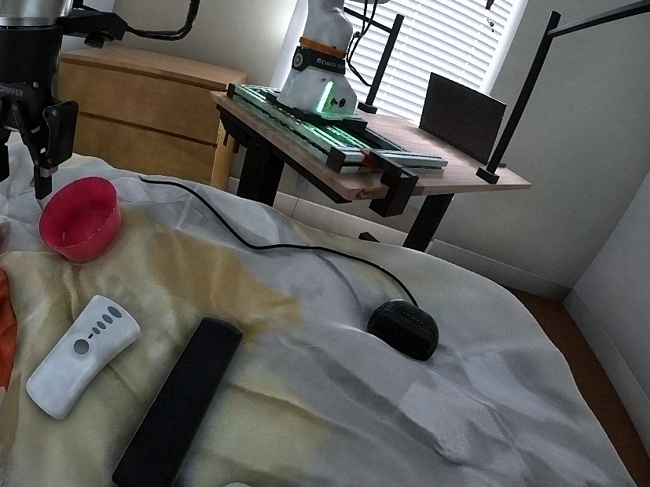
Give me the range from the camera to the pinkish-red bowl seen at x=82, y=222. -> around 420 mm
As seen in the photo, which lies farther from the camera: the black bar seen at x=161, y=463 or the black rectangular panel seen at x=447, y=120? -> the black rectangular panel
Tell me the distance from the viewpoint to the black cable seen at x=355, y=258. -> around 585 mm
Need to know how much deeper the dresser drawer seen at x=168, y=113 is than the white remote seen at x=109, y=322. -> around 972 mm
